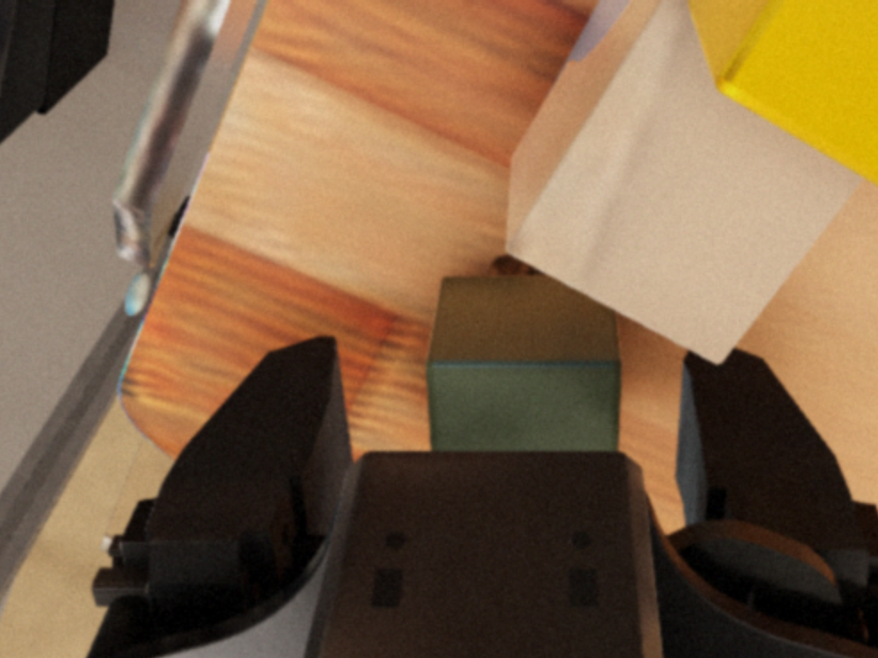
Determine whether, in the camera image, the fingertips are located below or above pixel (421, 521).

Above

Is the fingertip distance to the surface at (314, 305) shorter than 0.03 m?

No

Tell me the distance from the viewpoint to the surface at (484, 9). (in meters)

~0.18 m

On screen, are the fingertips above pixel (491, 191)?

No

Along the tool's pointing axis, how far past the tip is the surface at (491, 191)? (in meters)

~0.02 m

